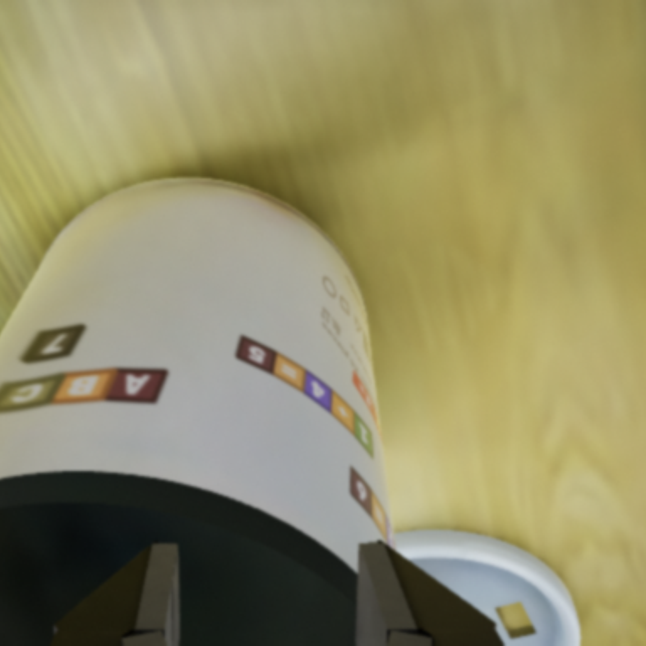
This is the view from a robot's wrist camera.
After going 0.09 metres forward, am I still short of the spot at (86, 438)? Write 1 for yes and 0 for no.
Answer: 0
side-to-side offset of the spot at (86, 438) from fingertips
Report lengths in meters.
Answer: 0.051 metres left
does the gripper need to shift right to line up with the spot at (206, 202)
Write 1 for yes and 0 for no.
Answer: 0
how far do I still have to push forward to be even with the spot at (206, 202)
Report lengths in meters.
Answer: approx. 0.193 metres
